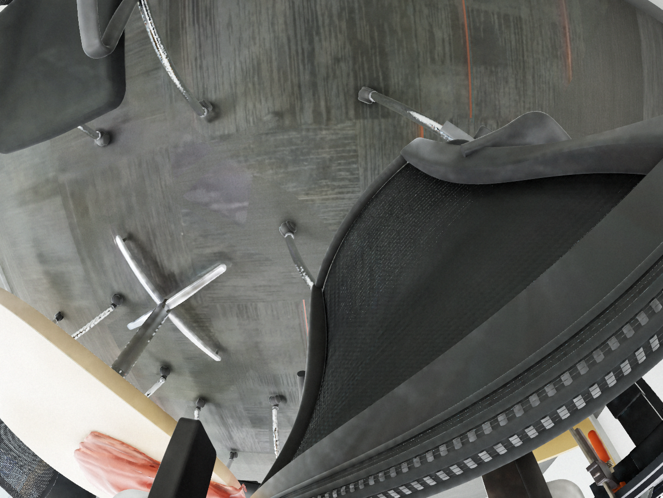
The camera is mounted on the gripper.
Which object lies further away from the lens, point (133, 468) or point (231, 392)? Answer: Point (231, 392)
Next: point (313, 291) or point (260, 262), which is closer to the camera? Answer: Point (313, 291)
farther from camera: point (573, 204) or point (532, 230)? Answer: Point (532, 230)
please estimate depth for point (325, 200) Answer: 0.981 m
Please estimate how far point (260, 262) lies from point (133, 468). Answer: 0.777 m
